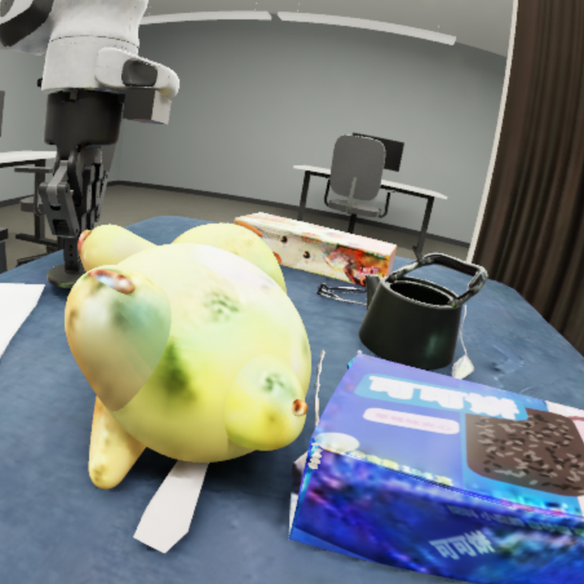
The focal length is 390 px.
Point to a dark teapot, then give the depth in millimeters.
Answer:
[406,324], 310 millimeters

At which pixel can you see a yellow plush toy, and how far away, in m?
[211,305], 0.151 m

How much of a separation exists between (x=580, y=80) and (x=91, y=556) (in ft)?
2.92

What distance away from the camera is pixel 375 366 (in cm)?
20.3

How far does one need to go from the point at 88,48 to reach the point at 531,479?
0.40m

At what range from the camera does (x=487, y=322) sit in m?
0.45

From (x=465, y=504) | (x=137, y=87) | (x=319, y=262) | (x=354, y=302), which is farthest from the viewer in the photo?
(x=319, y=262)

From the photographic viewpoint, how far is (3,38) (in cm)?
24.9

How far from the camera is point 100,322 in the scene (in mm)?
121

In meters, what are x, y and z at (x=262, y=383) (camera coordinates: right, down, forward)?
(-0.011, 0.034, 0.143)

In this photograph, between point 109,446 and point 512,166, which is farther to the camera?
point 512,166

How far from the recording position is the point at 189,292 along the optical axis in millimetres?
151

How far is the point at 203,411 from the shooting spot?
0.453ft

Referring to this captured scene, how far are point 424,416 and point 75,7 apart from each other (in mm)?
389

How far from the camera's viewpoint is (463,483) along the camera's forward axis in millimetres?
122

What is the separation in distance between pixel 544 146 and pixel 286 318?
700 millimetres

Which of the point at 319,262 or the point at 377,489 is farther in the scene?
the point at 319,262

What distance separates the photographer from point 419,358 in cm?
31.1

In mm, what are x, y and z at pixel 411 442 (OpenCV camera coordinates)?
(48, 60, 142)
